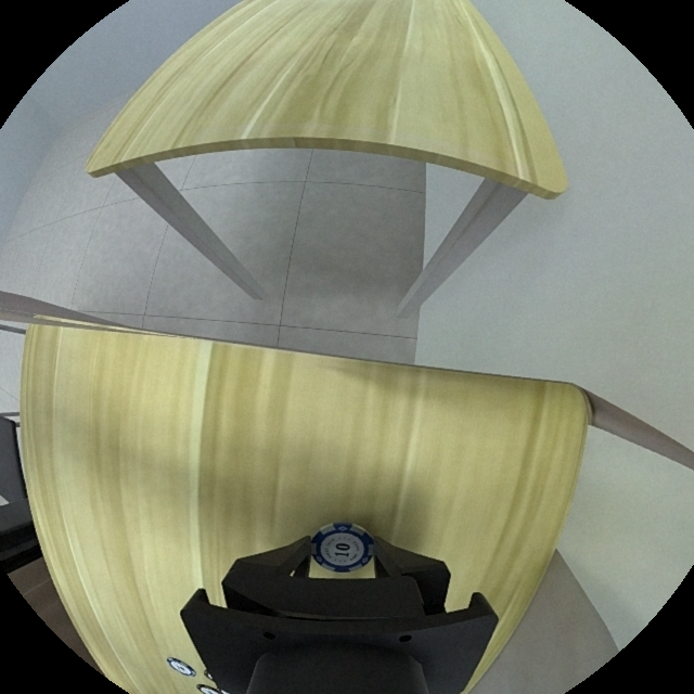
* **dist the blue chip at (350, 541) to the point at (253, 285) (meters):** 0.797
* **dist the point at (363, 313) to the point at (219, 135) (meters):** 0.762
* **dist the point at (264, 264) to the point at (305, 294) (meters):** 0.197
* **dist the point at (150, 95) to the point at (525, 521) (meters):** 0.661
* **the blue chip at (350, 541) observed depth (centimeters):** 14.5
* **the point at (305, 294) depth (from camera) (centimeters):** 94.2
